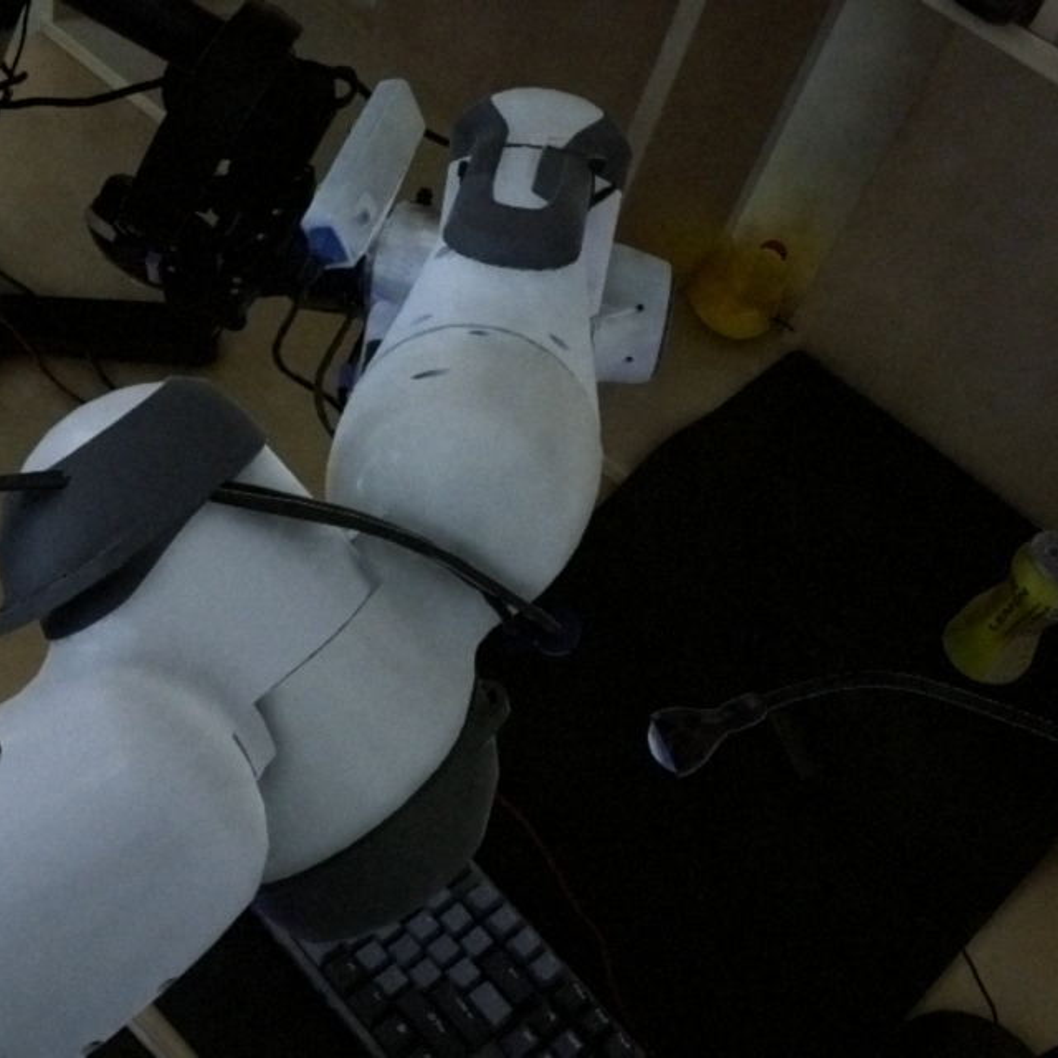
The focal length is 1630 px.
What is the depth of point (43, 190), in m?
1.411
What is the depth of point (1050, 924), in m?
1.125
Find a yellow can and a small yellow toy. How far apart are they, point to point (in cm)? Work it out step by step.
Yellow can: pixel (996, 655), depth ≈ 118.7 cm
Small yellow toy: pixel (738, 313), depth ≈ 138.2 cm
Difference in the image plane ≈ 30.6 cm
Depth difference = 138.2 − 118.7 = 19.5 cm
Distance = √(difference in the image plane² + depth difference²) = √(30.6² + 19.5²) = 36.3 cm
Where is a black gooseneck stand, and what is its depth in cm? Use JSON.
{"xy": [680, 729], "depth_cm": 74.0}
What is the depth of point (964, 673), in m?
1.207
